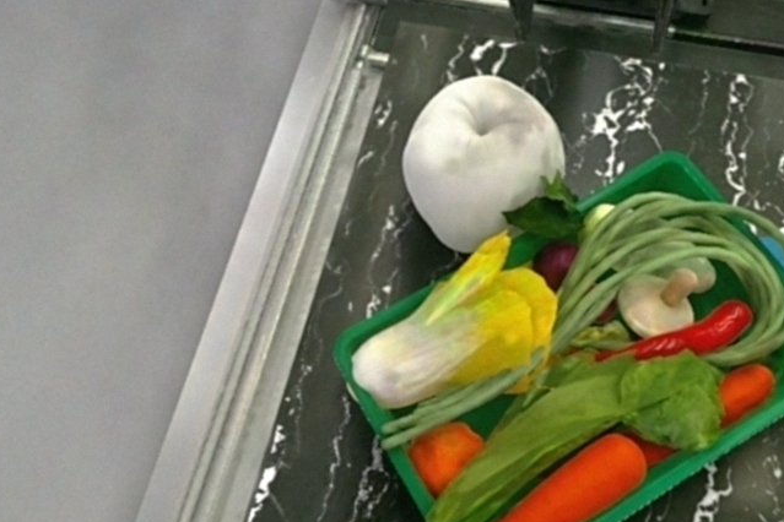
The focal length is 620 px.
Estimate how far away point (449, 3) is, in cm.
71.9
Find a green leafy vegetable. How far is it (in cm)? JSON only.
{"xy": [557, 413], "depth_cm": 48.8}
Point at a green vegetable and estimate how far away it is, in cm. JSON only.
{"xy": [661, 423], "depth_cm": 47.8}
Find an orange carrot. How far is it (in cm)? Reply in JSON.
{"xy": [577, 479], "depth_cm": 45.9}
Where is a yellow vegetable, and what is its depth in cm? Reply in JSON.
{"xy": [450, 329], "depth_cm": 48.7}
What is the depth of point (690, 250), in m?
0.499
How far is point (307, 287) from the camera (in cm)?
64.2
